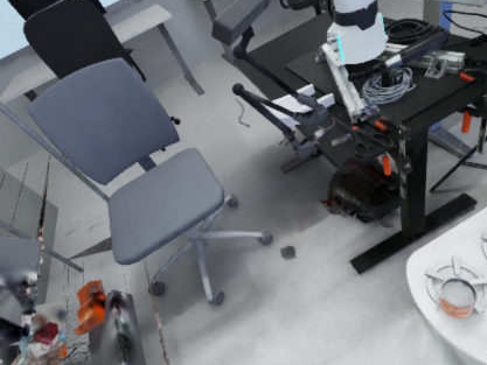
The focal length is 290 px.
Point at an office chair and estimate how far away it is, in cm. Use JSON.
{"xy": [113, 134], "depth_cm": 125.6}
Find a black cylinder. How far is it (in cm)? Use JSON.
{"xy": [438, 39], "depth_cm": 77.6}
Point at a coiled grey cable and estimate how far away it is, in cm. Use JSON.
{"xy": [395, 96], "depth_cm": 77.7}
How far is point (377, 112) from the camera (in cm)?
77.2
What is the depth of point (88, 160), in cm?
123.6
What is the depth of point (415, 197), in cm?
105.6
